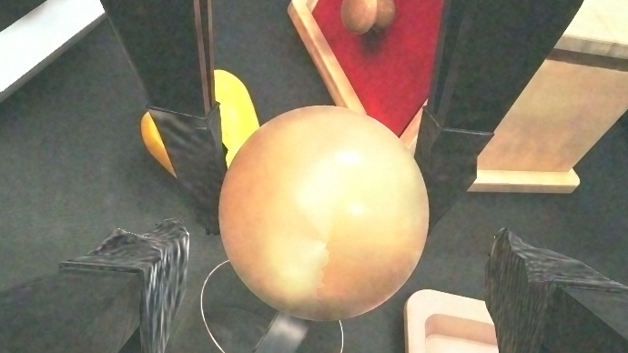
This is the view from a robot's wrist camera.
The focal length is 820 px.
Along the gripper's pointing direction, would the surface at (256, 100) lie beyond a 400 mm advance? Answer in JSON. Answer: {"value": false}
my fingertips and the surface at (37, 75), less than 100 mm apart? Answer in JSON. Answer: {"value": false}
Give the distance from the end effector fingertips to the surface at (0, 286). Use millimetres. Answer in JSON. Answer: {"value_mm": 189}
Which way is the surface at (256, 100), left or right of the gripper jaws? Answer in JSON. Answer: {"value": "left"}
